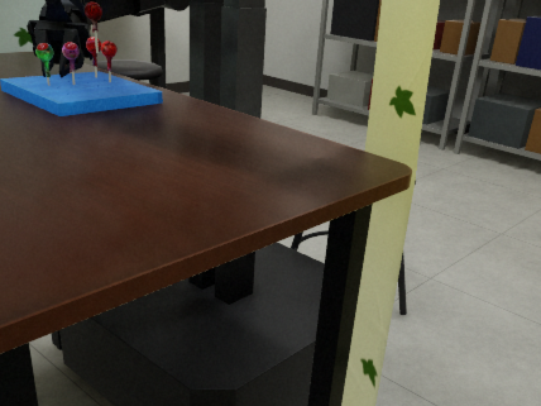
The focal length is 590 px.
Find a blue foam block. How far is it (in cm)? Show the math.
Position in the image: (86, 90)
Edge pixels: (17, 98), (151, 88)
Apparent size = √((151 - 17)² + (98 - 88)²) = 134 px
Physical size ≈ 20.7 cm
Distance from the camera = focal length · physical size / apparent size = 590 · 20.7 / 134 = 91.1 cm
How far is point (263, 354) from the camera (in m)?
1.224
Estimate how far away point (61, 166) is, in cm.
67.0
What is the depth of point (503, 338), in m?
1.788
